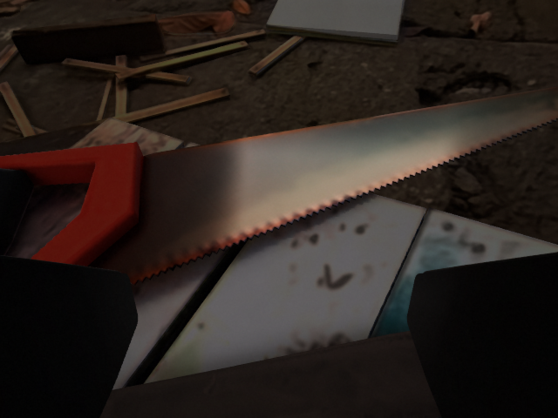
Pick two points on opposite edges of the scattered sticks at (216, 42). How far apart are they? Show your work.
True span ≈ 21.8 cm
Edge pixels: (165, 54), (265, 32)
Span in the image = √((265 - 165)² + (54 - 32)²) = 102 px
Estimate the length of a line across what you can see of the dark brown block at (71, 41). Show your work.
True span ≈ 31.4 cm
Edge pixels: (16, 48), (162, 32)
Span in the image = √((162 - 16)² + (48 - 32)²) = 147 px
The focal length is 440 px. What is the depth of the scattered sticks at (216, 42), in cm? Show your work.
Depth = focal length × true span / span in the image = 440 × 21.8 / 102 = 94.0 cm
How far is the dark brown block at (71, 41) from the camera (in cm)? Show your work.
Depth = focal length × true span / span in the image = 440 × 31.4 / 147 = 94.0 cm
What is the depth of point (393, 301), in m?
0.207
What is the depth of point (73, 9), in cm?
107.7
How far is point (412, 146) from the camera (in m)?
0.274
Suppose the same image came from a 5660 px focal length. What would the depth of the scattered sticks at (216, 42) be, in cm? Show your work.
Depth = focal length × true span / span in the image = 5660 × 21.8 / 102 = 1209.7 cm
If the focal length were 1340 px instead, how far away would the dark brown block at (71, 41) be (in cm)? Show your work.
Depth = focal length × true span / span in the image = 1340 × 31.4 / 147 = 286.2 cm
